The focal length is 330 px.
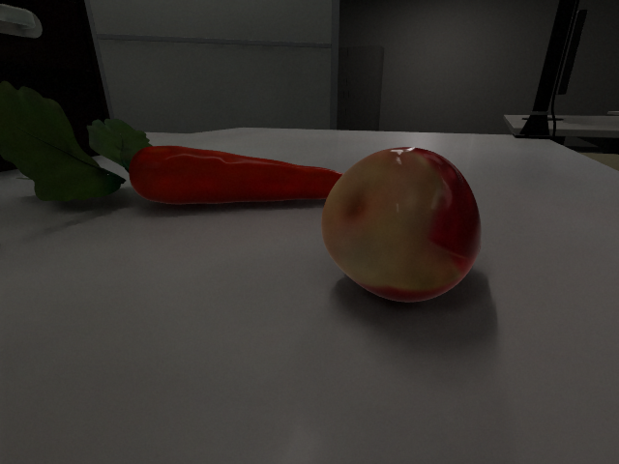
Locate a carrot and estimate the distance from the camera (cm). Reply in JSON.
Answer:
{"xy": [185, 173], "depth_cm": 23.0}

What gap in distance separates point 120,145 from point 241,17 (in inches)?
49.83

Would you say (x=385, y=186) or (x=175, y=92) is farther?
(x=175, y=92)

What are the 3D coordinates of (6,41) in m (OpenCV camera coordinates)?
(-0.343, -0.216, 0.371)

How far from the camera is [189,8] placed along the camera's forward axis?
4.013ft

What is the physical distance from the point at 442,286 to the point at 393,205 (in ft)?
0.11

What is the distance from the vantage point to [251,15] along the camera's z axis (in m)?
1.29

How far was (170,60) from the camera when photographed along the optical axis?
4.147 feet

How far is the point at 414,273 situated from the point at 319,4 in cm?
155.6

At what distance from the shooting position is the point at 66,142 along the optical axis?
0.22 m

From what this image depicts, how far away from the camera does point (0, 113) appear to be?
7.21 inches

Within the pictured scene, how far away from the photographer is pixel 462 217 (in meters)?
0.10

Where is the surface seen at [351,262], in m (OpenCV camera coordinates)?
(0.015, 0.011, 0.114)

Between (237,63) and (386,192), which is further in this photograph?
(237,63)

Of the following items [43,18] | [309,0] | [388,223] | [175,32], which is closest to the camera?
[388,223]

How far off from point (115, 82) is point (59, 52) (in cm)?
96.7

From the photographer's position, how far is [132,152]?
0.896 feet

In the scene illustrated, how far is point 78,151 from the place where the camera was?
228 mm
